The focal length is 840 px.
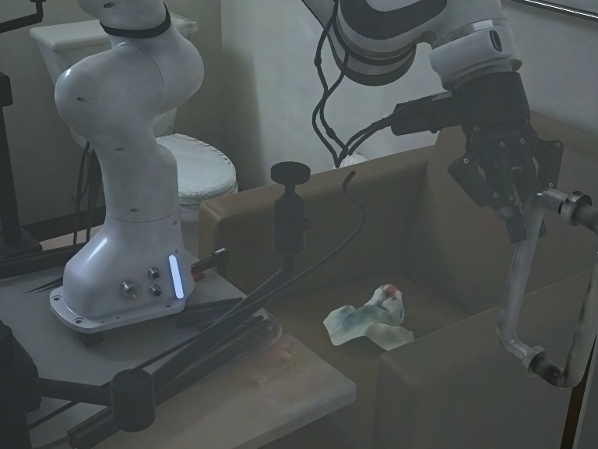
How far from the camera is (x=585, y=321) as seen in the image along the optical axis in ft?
2.731

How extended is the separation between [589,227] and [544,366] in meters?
0.183

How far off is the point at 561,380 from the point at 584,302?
0.102m

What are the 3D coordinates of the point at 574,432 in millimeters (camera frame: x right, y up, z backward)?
(523, -394, -1587)

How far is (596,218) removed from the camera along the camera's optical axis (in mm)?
791

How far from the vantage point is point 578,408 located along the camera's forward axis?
1.560m

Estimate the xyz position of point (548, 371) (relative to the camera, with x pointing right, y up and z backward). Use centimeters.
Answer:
(26.8, -15.7, -89.6)

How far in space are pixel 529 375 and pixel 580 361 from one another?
0.244 feet

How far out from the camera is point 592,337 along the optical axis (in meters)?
0.841

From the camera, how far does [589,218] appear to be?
0.796 meters

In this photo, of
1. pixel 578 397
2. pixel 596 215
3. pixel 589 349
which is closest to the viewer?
pixel 596 215

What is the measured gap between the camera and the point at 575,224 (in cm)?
81.9

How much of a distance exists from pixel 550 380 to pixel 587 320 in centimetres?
9.8

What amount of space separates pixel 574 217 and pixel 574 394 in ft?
2.704

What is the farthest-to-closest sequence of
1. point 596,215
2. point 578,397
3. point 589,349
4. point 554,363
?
point 578,397 → point 554,363 → point 589,349 → point 596,215

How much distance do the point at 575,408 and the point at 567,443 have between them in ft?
0.268

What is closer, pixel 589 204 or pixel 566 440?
pixel 589 204

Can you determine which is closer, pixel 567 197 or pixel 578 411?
pixel 567 197

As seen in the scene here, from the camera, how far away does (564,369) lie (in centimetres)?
87.3

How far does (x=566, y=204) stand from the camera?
0.809 m

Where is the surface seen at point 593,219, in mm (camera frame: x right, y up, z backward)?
(280, 5, -793)

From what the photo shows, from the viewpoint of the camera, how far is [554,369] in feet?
2.936

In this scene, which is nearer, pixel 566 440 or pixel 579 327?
pixel 579 327
